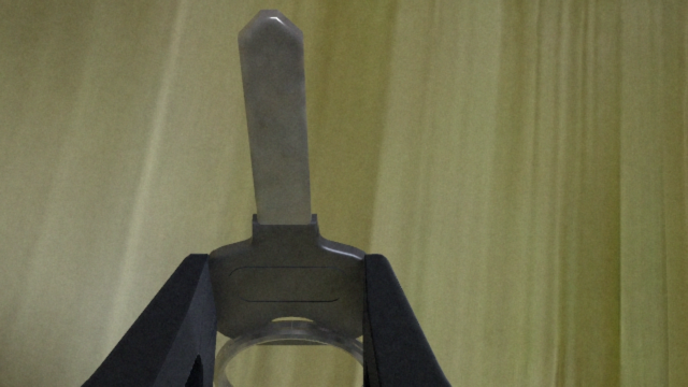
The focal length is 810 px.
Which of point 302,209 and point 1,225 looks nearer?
point 302,209

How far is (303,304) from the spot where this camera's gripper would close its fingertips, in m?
0.004

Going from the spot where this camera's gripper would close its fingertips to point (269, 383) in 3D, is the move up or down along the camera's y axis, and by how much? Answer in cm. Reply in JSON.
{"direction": "down", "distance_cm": 5.0}

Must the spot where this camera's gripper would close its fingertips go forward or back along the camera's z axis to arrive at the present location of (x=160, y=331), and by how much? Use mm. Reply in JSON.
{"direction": "back", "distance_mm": 26}

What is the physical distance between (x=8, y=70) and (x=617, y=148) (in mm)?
280

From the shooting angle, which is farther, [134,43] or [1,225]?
[134,43]

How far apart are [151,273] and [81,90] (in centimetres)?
6.3

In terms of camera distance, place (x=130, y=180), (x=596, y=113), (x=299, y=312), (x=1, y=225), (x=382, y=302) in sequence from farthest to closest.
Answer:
(x=596, y=113) > (x=130, y=180) > (x=1, y=225) > (x=299, y=312) > (x=382, y=302)

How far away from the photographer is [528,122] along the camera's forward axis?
0.366 m

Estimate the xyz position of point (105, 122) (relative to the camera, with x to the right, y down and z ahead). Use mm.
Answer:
(-77, -23, 260)

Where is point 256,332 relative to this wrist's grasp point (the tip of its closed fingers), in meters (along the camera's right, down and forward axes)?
(-0.006, 0.009, 0.005)

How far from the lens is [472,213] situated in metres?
0.335

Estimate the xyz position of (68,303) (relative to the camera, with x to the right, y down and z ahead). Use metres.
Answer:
(-0.082, 0.033, 0.240)

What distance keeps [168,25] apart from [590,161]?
210 millimetres

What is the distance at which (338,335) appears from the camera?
13.0 centimetres

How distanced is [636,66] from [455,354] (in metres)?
0.200

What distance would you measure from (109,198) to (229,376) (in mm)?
69

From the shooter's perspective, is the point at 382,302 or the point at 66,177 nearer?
the point at 382,302

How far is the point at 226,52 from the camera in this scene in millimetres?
290

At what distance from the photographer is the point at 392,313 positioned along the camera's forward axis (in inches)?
4.06

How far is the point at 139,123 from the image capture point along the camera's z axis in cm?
26.6

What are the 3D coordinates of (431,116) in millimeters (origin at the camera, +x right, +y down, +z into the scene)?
(36, -32, 335)

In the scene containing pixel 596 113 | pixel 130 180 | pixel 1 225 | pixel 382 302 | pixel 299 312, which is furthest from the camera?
pixel 596 113

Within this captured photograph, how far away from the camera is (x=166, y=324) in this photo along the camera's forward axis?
10.1cm

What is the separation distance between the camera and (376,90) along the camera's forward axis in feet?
1.059

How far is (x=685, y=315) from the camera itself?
15.47 inches

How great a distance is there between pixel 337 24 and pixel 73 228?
5.26 inches
